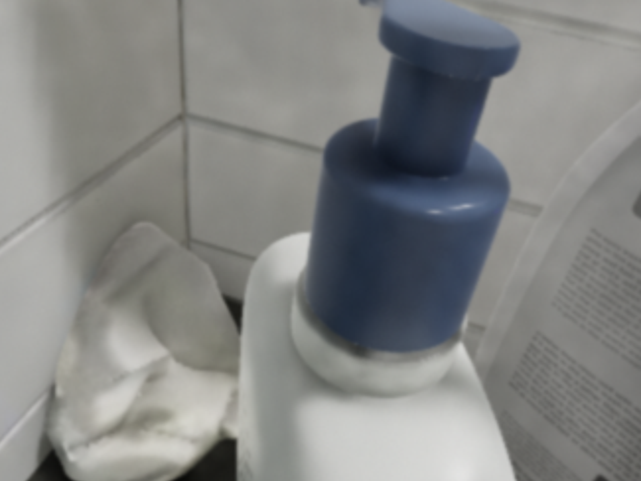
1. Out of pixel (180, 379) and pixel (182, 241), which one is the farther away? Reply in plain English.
I'd go with pixel (182, 241).
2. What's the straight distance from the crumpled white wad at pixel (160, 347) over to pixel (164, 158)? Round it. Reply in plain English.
roughly 8 cm
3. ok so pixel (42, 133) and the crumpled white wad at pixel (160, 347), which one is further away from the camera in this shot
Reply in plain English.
I'd go with the crumpled white wad at pixel (160, 347).
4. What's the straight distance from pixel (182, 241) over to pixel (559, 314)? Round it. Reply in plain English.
It comes to 19 cm.
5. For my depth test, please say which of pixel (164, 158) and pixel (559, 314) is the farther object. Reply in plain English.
Looks like pixel (164, 158).
